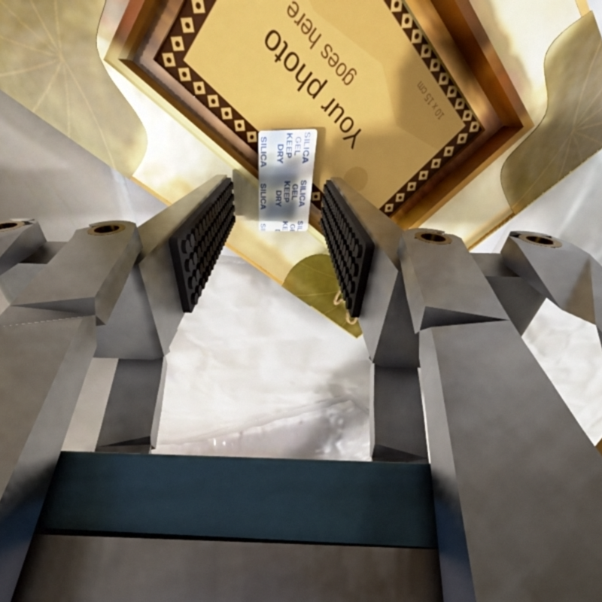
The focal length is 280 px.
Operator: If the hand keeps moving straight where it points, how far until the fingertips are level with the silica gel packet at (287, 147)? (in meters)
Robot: Approximately 0.013m
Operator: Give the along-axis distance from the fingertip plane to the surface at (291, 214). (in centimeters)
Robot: Approximately 1.3cm
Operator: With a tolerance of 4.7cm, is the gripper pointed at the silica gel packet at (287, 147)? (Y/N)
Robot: Y
